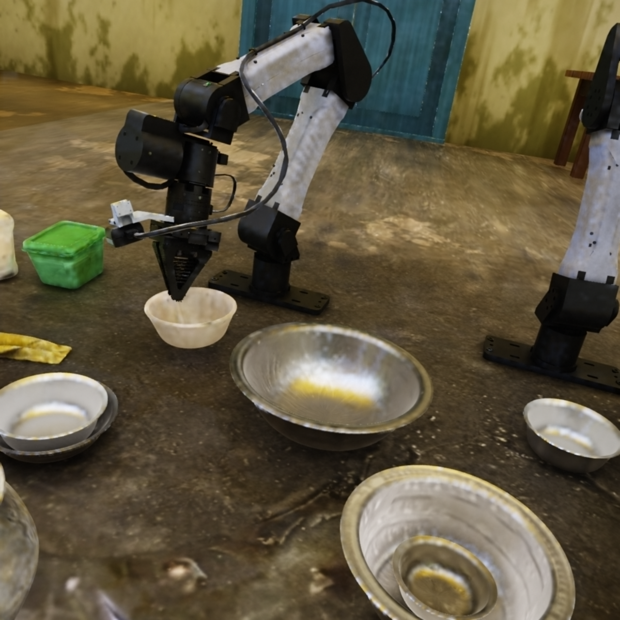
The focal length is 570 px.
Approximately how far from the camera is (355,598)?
45.3 centimetres

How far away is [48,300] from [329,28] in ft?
1.844

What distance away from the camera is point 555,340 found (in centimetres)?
81.4

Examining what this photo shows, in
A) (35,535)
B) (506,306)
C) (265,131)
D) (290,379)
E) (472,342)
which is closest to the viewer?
(35,535)

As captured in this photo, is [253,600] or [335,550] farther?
[335,550]

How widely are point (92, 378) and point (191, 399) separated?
12.3 centimetres

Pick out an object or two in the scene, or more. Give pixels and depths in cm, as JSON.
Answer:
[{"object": "large steel bowl", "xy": [324, 409], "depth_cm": 67.9}, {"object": "small steel bowl", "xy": [444, 580], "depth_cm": 47.6}, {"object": "green plastic container", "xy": [62, 233], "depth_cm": 89.8}, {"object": "cream container", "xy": [200, 313], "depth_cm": 78.2}, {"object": "yellow cloth", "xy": [8, 347], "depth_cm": 69.4}]

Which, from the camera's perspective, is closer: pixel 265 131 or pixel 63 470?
pixel 63 470

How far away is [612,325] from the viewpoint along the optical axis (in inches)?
40.90

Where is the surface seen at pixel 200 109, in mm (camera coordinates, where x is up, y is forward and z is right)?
(245, 696, -134)

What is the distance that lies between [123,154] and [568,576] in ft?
2.028

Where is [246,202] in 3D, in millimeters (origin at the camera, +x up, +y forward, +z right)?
(277, 1464, -164)

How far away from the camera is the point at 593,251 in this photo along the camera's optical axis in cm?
75.3

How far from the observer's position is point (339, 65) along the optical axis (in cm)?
82.3

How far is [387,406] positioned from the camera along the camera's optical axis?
0.666 m

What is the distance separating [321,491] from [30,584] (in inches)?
10.57

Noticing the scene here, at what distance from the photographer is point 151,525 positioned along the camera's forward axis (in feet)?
1.614

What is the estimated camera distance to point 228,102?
2.271ft
